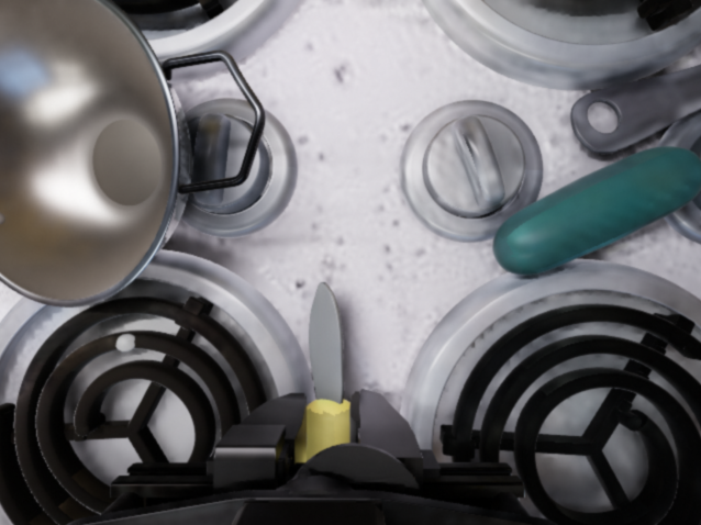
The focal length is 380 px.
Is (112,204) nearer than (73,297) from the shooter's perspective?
No

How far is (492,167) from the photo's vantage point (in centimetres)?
12.9

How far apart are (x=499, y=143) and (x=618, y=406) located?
4.03 inches

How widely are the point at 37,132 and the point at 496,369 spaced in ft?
0.62

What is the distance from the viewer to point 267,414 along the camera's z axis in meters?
0.12

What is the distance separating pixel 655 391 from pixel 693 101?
0.347 feet

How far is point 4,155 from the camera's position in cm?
14.2

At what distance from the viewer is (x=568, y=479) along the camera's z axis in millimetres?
144

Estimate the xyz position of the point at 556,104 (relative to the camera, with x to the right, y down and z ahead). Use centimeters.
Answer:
(8.0, -6.1, 14.9)

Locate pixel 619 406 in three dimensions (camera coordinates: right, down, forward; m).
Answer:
(0.095, 0.051, 0.136)

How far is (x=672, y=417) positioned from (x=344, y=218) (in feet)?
0.44

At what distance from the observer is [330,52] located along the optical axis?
5.97 inches

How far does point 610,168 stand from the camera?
13.1cm

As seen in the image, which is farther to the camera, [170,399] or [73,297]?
[170,399]

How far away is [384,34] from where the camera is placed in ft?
0.49

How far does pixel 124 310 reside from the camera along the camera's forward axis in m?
0.14
